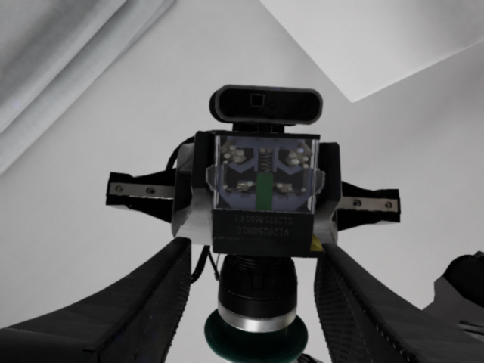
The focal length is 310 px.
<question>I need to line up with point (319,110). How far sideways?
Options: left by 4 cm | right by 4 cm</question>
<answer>right by 4 cm</answer>
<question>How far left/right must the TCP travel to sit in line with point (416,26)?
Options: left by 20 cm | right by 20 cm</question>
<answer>right by 20 cm</answer>
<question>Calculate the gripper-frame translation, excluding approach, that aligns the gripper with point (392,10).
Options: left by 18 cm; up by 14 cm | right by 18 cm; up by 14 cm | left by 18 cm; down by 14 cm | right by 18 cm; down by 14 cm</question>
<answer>right by 18 cm; up by 14 cm</answer>
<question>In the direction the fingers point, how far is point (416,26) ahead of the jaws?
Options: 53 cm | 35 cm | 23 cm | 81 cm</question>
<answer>35 cm</answer>
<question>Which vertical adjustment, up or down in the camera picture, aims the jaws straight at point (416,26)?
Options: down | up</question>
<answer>up</answer>
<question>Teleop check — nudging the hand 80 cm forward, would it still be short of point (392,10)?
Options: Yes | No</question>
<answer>No</answer>
